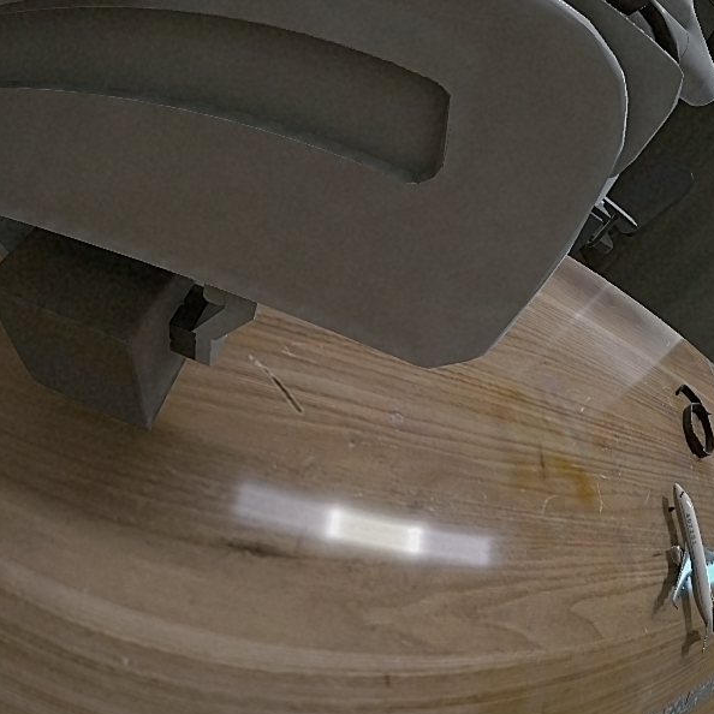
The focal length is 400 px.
Next, the distance between the point at (445, 661) and the toy airplane at (695, 565).
Answer:
24.7cm.
From the camera, how far is the toy airplane at (695, 565)?
Answer:
20.6cm.
How far from the camera would you say the point at (198, 299) is?
Answer:
11.2cm.
What's the camera depth reading for the point at (573, 234)?
Answer:
5.4cm.
From where the camera stands, is the point at (167, 266) or the point at (361, 567) closer?
Answer:
The point at (167, 266).
